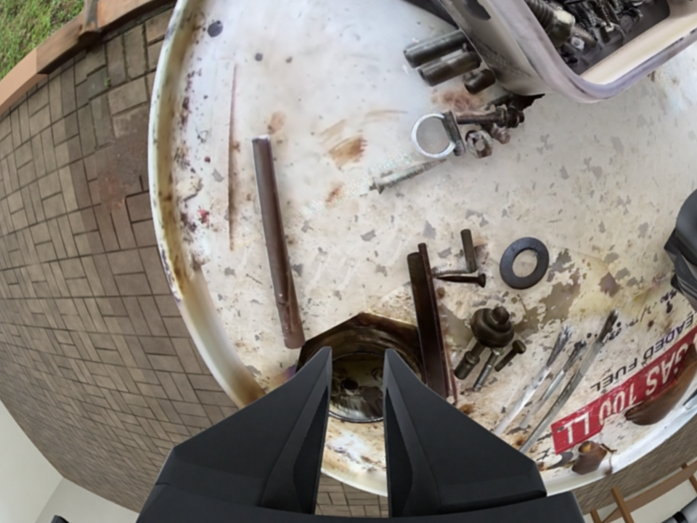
[INFO] range to the long thin brush at (565, 397) (centimetres): 17.9
[INFO] direct distance the thin reddish-brown tube at (276, 249)–the spot at pixel (535, 59) (centimetres): 12.8
[INFO] which farther the hose clamp at (451, 122) vs the dark steel washer at (539, 247): dark steel washer
[INFO] the spot at pixel (472, 122) z-depth (centimetres): 12.3
[INFO] the thin reddish-brown tube at (276, 249) distance from viewpoint (centimetres): 14.6
[INFO] the dark steel washer at (539, 247) ↔ the long thin brush at (565, 397) distance (centimetres): 12.4
[INFO] depth of the spot at pixel (549, 47) (centimetres): 6.5
[INFO] nearer item, the spot at pixel (547, 59) vs the dark reddish-brown bar at (431, 325): spot at pixel (547, 59)
